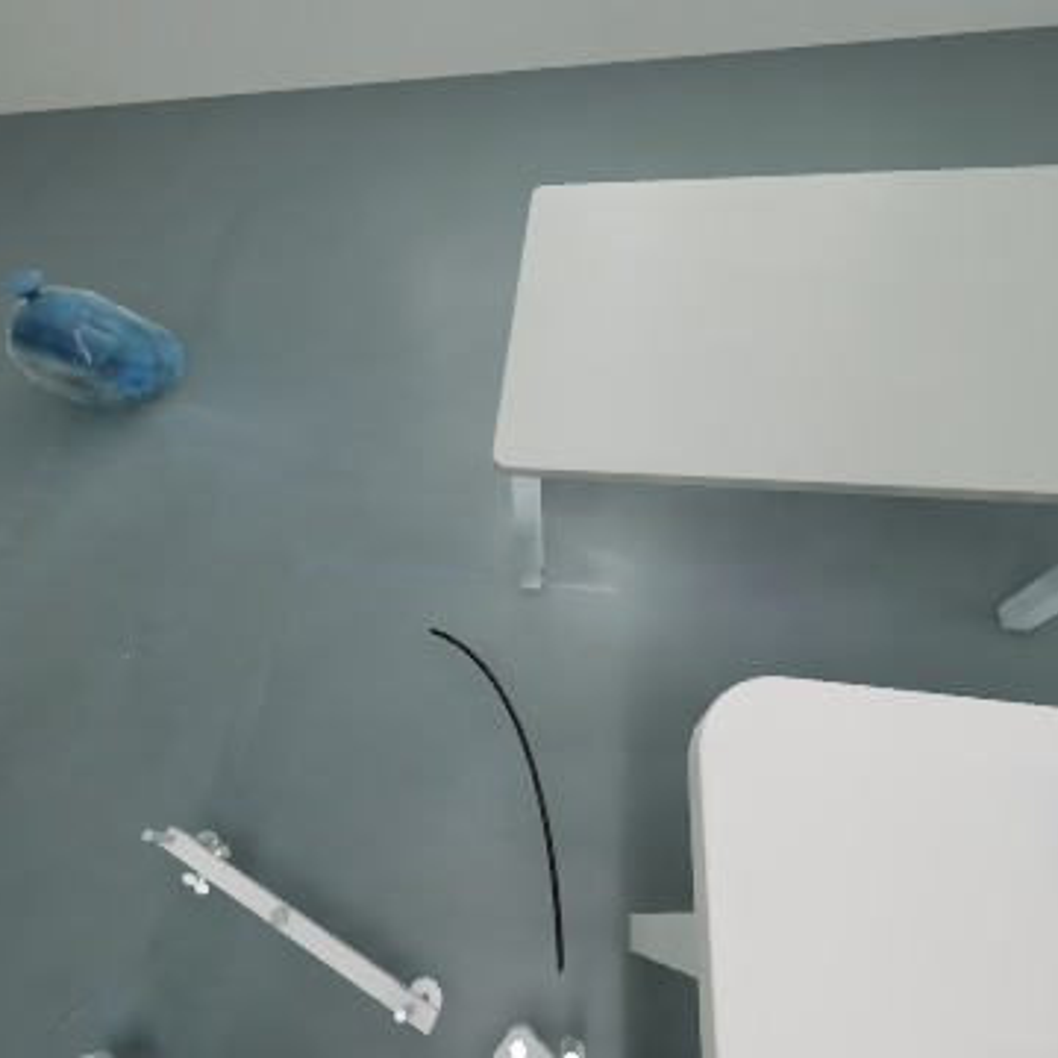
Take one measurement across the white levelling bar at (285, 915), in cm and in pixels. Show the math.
Actual size ≈ 41.8 cm
Edges: (161, 832), (437, 1018)
Size in the image = √((437 − 161)² + (1018 − 832)²) = 333 px
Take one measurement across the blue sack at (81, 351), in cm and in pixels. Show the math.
Actual size ≈ 22.7 cm
Edges: (63, 393), (105, 298)
Size in the image = √((105 − 63)² + (393 − 298)²) = 104 px
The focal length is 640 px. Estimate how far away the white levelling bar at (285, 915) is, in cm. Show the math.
Distance from the camera = focal length × actual size / size in the image = 640 × 41.8 / 333 = 80.3 cm
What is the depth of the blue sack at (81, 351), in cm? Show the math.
Distance from the camera = focal length × actual size / size in the image = 640 × 22.7 / 104 = 139.7 cm
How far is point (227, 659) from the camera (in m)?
1.113
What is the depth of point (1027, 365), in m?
0.709
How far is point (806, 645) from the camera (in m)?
0.991
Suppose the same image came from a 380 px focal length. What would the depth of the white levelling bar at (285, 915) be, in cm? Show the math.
Distance from the camera = focal length × actual size / size in the image = 380 × 41.8 / 333 = 47.7 cm
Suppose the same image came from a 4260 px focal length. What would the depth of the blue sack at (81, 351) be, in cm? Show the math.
Distance from the camera = focal length × actual size / size in the image = 4260 × 22.7 / 104 = 929.8 cm
